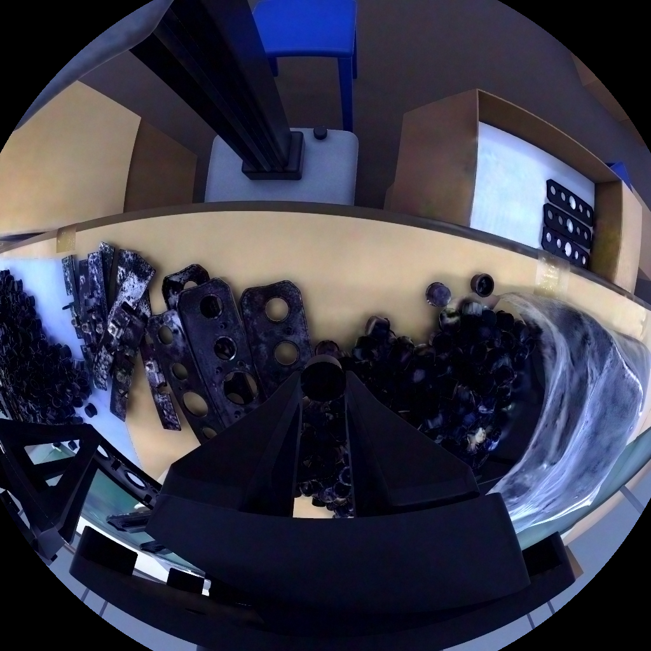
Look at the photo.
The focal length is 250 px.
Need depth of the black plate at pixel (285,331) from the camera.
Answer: Approximately 19.9 cm.
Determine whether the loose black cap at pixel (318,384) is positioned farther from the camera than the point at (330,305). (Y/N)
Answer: N.
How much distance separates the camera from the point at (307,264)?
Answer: Approximately 19.3 cm.
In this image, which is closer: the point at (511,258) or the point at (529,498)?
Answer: The point at (529,498).
